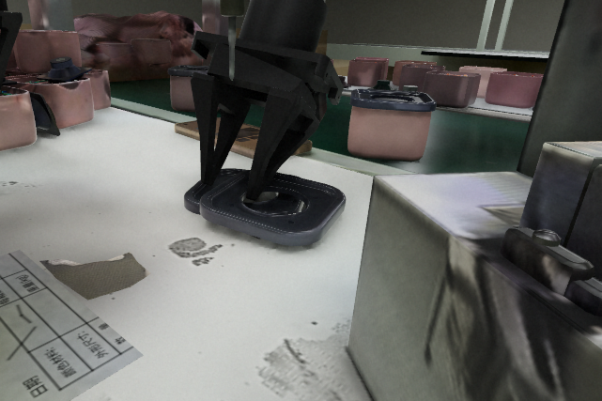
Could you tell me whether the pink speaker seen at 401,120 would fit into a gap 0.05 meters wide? Nope.
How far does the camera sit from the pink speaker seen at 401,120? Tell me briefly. Roughly 0.442 meters.
